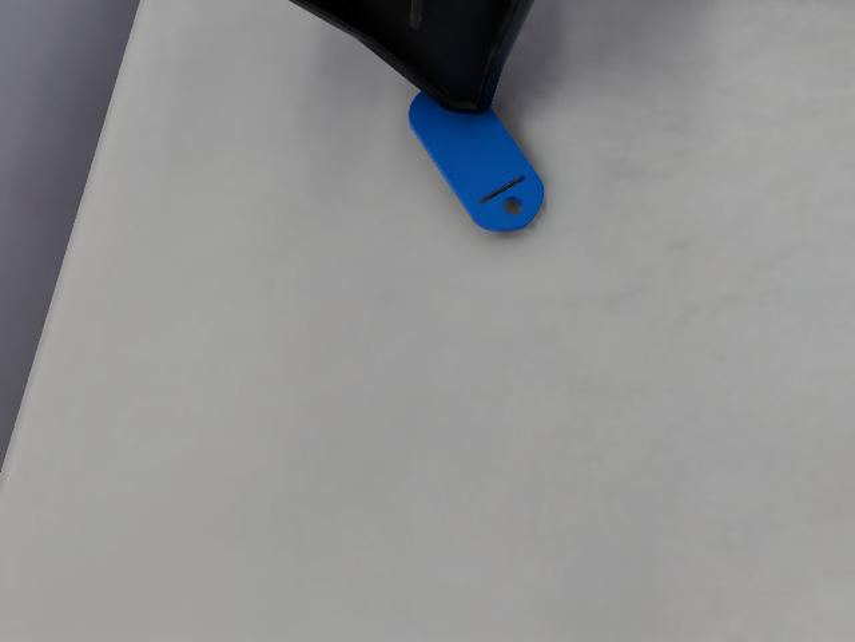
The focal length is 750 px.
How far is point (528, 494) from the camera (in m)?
0.182
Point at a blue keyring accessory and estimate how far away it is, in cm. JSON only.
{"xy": [450, 145], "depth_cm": 20.9}
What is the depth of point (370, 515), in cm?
20.3
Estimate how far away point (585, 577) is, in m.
0.168
